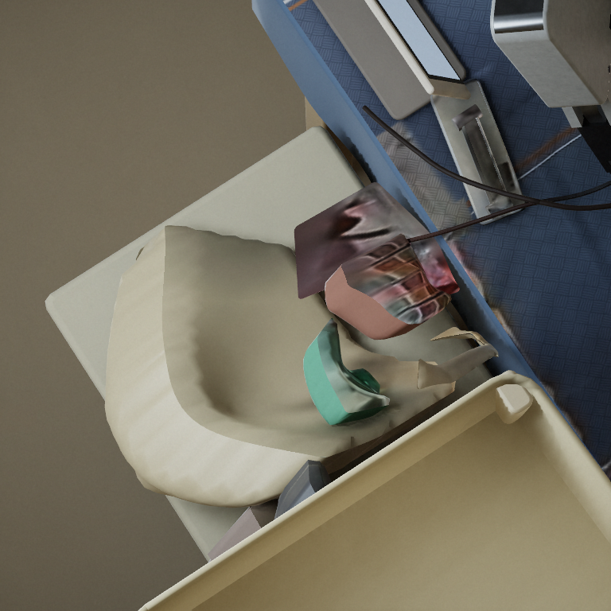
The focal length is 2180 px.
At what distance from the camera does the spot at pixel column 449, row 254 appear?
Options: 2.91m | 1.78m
1.78m
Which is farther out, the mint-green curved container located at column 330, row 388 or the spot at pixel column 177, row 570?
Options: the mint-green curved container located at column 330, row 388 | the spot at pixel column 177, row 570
the spot at pixel column 177, row 570
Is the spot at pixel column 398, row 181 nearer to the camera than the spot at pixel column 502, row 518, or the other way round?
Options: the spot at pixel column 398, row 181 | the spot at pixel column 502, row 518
the spot at pixel column 502, row 518
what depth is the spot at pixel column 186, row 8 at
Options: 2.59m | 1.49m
2.59m
